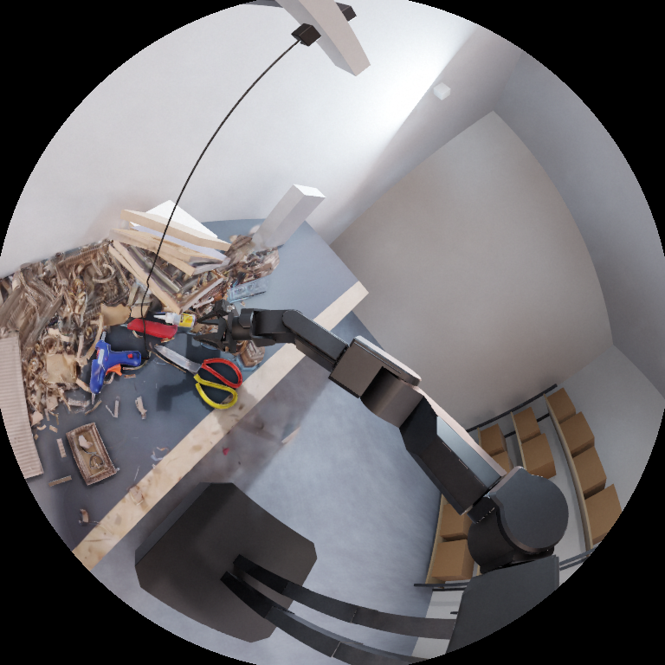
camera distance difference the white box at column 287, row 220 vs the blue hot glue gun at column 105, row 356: 50.9 cm
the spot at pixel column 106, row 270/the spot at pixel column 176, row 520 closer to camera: the spot at pixel column 106, row 270
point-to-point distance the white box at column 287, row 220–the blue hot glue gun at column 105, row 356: 74.2 cm
